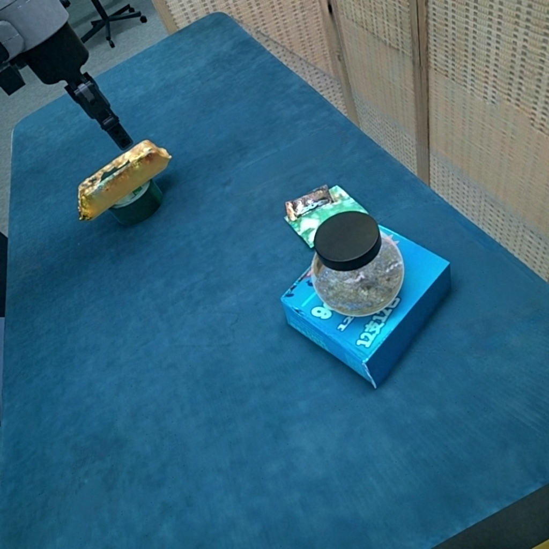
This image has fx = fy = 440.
<question>Range to the point at (271, 224)? Measure in cm. Format: JSON</question>
<answer>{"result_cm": 70.4}</answer>
<question>Camera-wise, the point at (168, 104) or the golden snack package seen at (146, 153), which is closer? Format: JSON</question>
<answer>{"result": "golden snack package seen at (146, 153)"}</answer>
<question>Could you tell me how far apart the small brown snack packet seen at (320, 194) and the point at (271, 224) really are? Measure in cm. Format: JSON</question>
<answer>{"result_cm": 9.1}</answer>
<question>Which is nearer to us in this shot, the point at (497, 179) or the small brown snack packet seen at (320, 194)? Format: JSON</question>
<answer>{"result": "small brown snack packet seen at (320, 194)"}</answer>
<question>The point at (495, 499) is how far from the camera? Measure in cm. Format: JSON</question>
<answer>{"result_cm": 39.9}</answer>
